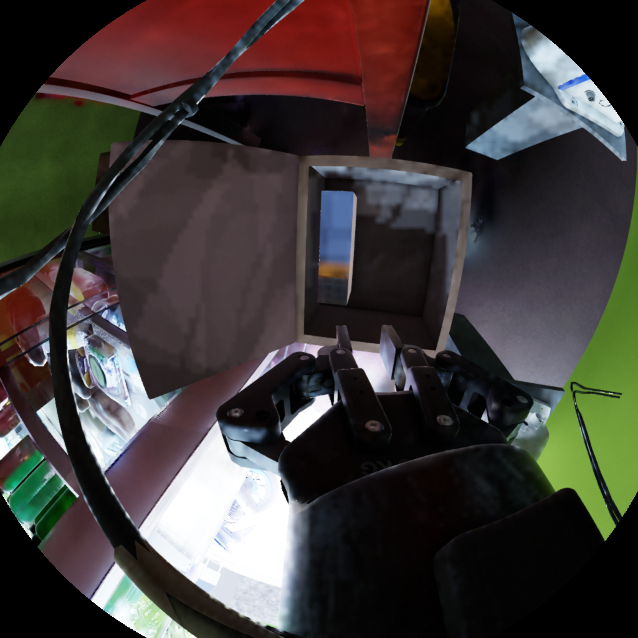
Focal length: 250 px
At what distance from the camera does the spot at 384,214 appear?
The estimated depth of the spot at 384,214 from the camera is 39.5 centimetres.
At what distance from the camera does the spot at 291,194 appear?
The estimated depth of the spot at 291,194 from the camera is 25.9 centimetres.
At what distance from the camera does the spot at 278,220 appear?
The estimated depth of the spot at 278,220 from the camera is 26.0 centimetres.
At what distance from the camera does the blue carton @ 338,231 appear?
The estimated depth of the blue carton @ 338,231 from the camera is 34.2 centimetres.
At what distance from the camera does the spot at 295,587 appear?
The estimated depth of the spot at 295,587 from the camera is 2.7 centimetres.
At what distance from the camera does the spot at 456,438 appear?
The estimated depth of the spot at 456,438 from the camera is 7.0 centimetres.
